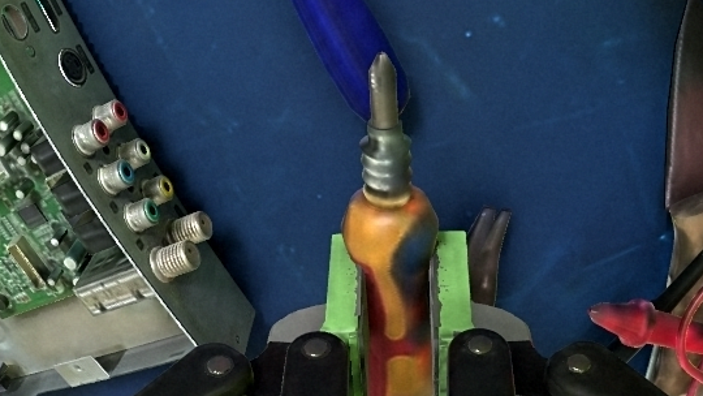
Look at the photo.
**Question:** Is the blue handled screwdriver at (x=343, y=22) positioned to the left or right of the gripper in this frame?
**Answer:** Left

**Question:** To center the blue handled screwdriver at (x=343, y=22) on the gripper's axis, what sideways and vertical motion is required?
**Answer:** 0.015 m to the left; 0.054 m up

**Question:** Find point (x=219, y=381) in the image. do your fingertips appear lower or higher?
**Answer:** Higher

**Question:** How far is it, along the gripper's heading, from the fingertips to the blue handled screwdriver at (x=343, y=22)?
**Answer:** Approximately 0.029 m

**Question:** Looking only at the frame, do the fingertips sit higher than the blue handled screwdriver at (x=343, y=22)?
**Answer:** No

